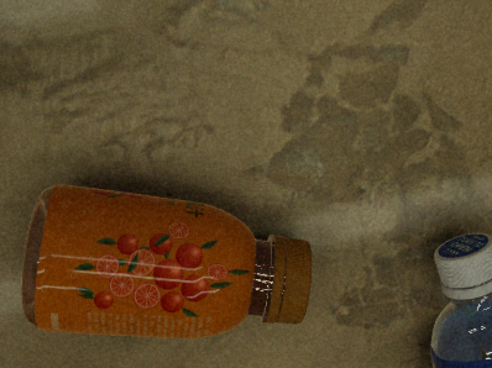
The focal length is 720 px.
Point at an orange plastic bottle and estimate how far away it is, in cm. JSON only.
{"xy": [123, 250], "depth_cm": 28.9}
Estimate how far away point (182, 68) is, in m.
0.328
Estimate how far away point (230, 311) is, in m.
0.306
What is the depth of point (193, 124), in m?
0.336
